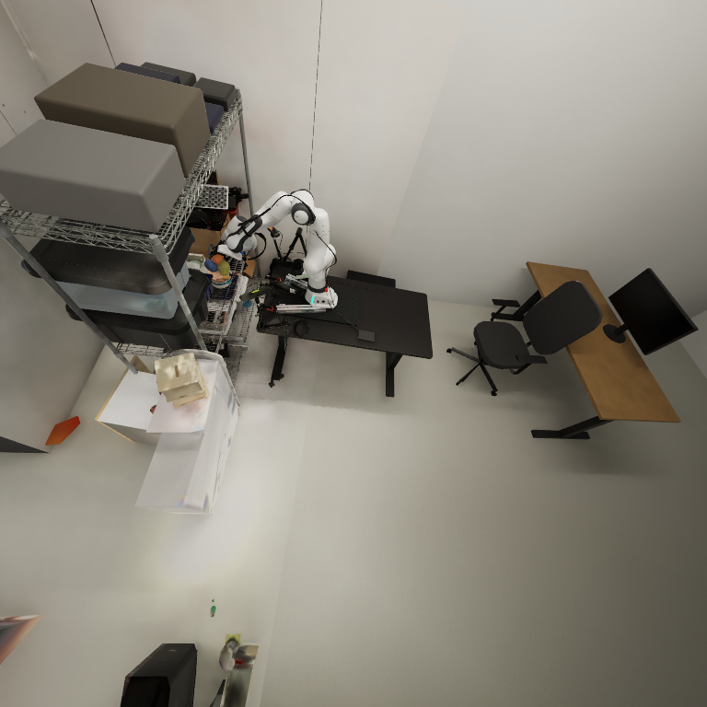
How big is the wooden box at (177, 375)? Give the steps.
Real span: about 20.1 cm
Opposite edges: (173, 356), (183, 397)
Span in the image = sqrt((183 - 173)^2 + (397 - 356)^2) = 42 px
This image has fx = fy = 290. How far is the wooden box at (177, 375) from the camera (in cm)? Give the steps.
Distance from the camera = focal length * real span / span in the image = 290 * 20.1 / 42 = 138.8 cm
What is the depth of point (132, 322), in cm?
145.6
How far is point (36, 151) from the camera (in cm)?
93.9
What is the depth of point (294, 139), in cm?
199.8
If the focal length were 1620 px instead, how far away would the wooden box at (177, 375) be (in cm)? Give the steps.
Distance from the camera = focal length * real span / span in the image = 1620 * 20.1 / 42 = 775.3 cm
